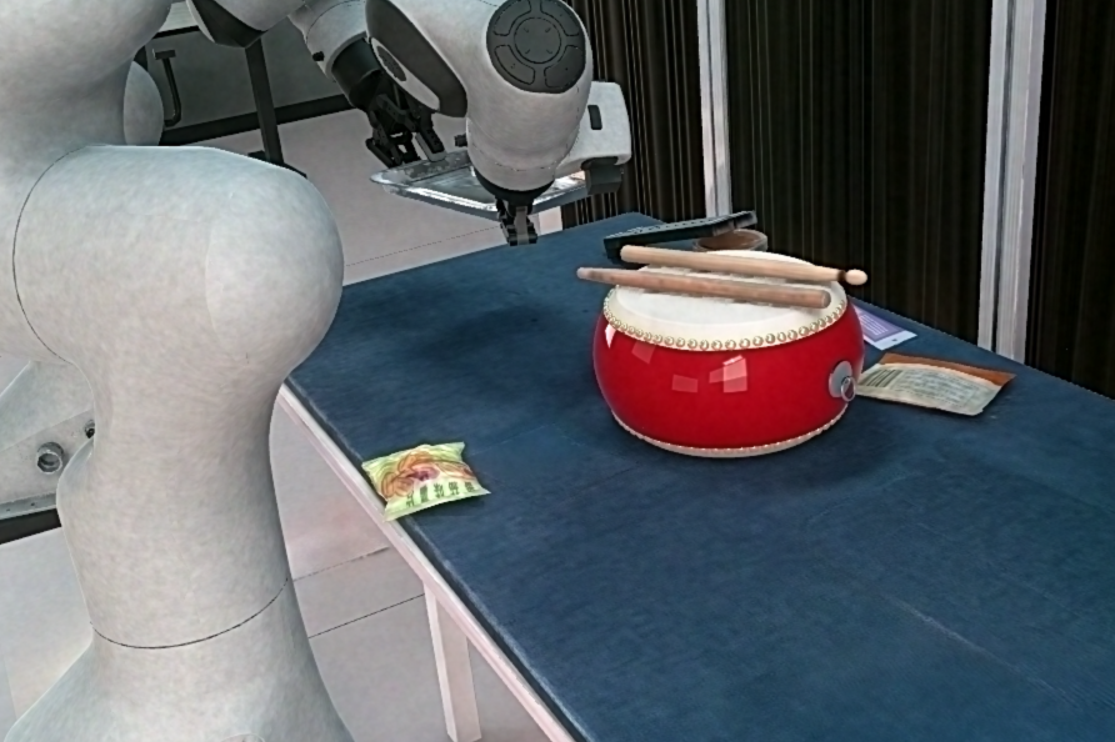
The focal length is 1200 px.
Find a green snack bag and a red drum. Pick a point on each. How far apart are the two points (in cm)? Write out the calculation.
Green snack bag: pixel (425, 481), depth ≈ 100.5 cm
Red drum: pixel (720, 347), depth ≈ 97.2 cm
Difference in the image plane ≈ 26.5 cm
Depth difference = 100.5 - 97.2 = 3.3 cm
Distance = sqrt(difference in the image plane^2 + depth difference^2) = sqrt(26.5^2 + 3.3^2) = 26.7 cm
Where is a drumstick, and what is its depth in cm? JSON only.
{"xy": [803, 295], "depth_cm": 98.4}
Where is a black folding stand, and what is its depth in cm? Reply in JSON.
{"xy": [683, 227], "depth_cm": 135.3}
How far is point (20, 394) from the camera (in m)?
1.071
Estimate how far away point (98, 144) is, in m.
0.583
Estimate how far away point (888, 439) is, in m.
1.026
